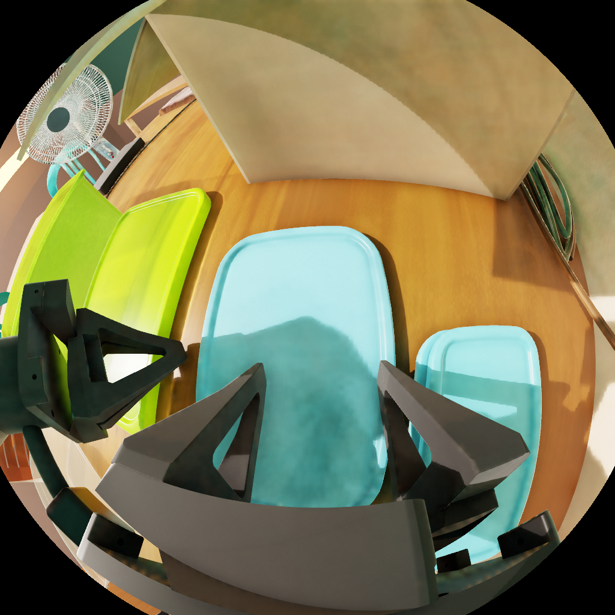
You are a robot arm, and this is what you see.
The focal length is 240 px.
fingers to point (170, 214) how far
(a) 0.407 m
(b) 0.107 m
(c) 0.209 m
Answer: c
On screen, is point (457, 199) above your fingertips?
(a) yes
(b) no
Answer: a
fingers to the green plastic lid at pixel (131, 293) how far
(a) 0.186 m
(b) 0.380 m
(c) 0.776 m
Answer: a
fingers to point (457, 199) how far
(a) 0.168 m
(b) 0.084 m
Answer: a
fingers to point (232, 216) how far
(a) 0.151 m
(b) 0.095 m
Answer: a
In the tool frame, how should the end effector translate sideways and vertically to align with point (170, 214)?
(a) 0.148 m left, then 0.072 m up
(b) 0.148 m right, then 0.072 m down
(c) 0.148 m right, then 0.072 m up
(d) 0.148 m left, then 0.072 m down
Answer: a
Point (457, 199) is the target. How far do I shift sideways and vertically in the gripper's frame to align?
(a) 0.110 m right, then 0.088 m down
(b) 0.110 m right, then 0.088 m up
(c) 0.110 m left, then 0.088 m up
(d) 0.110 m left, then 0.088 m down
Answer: b
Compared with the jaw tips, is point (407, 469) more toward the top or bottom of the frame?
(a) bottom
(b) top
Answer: a
